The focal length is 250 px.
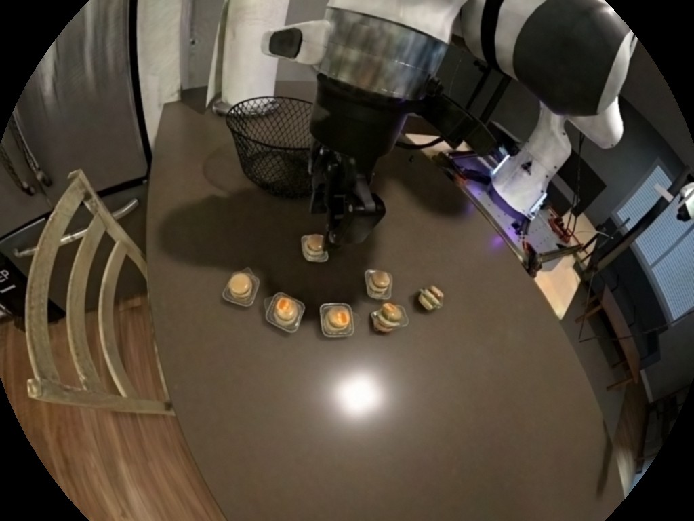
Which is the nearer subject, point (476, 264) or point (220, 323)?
point (220, 323)

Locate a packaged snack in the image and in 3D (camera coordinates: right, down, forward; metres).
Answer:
(314, 253), at (-0.039, -0.009, 0.308)

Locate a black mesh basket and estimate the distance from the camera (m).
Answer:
[244, 136], 0.282 m

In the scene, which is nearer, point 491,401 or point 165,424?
point 491,401

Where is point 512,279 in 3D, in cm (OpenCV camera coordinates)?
(32.8, 3.7, 42.4)

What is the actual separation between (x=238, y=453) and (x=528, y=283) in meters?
0.569

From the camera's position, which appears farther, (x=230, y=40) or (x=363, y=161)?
(x=230, y=40)

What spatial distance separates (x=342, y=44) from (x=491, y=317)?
0.404 metres

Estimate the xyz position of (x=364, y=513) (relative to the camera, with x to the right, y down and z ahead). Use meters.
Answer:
(0.018, 0.258, 0.164)

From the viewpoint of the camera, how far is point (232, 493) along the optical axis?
0.148 metres

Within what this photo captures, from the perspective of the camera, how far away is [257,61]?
0.409 m

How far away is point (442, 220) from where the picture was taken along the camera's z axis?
0.458 metres

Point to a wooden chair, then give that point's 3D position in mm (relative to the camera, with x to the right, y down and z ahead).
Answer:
(64, 217), at (-521, -79, 246)

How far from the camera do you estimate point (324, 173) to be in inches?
9.29

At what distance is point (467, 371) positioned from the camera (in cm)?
29.0

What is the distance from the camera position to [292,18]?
0.877 m

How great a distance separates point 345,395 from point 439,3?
332mm

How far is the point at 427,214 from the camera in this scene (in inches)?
17.96

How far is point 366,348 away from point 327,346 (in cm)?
4.6

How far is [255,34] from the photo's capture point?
352 millimetres
